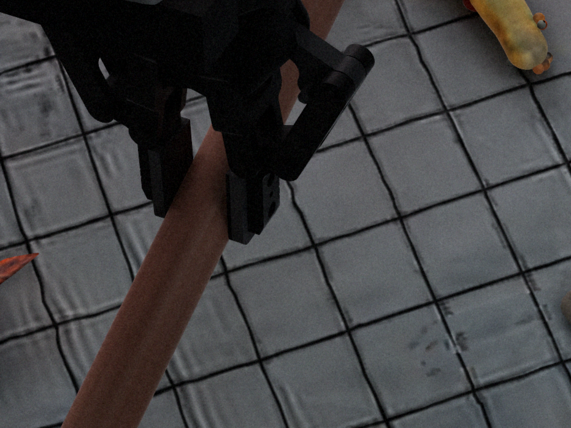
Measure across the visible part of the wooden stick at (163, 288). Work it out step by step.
Physical span ≈ 2.6 cm
Endpoints: (136, 275), (196, 305)
Span in the image = sqrt((196 - 136)^2 + (305 - 275)^2) = 67 px
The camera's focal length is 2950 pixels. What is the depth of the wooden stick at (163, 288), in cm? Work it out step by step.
Distance = focal length * physical span / span in the image = 2950 * 2.6 / 67 = 114.5 cm
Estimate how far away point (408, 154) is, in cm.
128.0
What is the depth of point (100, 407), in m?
1.10
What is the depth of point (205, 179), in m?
1.14
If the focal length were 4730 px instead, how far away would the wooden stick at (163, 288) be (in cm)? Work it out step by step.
Distance = focal length * physical span / span in the image = 4730 * 2.6 / 67 = 183.6 cm
